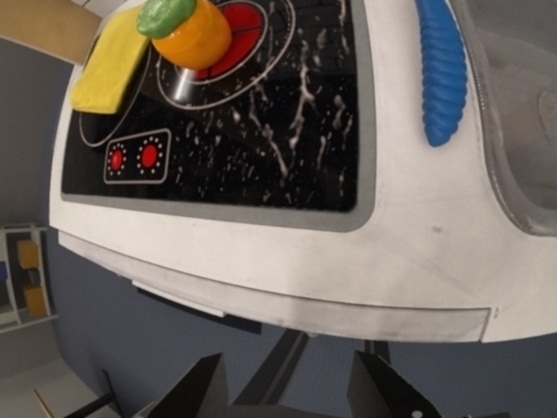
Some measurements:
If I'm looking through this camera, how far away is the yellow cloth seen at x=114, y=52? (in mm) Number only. 144
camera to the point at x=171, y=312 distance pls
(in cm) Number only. 113.8
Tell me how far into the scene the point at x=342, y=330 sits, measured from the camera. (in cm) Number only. 9.8
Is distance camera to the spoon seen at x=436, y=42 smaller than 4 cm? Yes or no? No
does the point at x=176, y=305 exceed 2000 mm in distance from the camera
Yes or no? No
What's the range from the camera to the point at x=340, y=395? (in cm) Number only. 84.7
